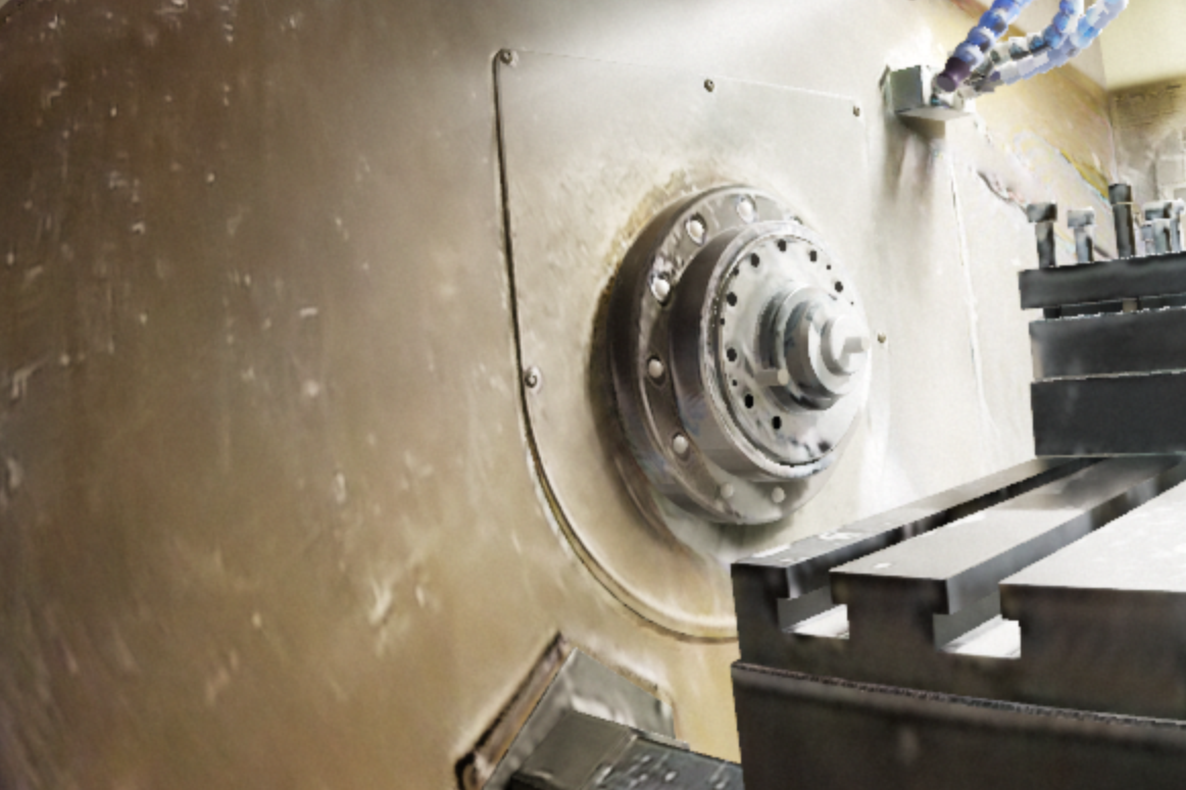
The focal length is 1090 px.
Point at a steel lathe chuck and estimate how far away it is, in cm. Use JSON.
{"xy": [721, 337], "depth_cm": 56.2}
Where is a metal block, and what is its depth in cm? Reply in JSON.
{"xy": [1148, 362], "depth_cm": 39.4}
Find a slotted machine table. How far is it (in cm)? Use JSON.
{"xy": [1131, 623], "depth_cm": 21.6}
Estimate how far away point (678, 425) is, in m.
0.575
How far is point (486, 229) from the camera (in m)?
0.520
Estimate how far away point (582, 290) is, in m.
0.559
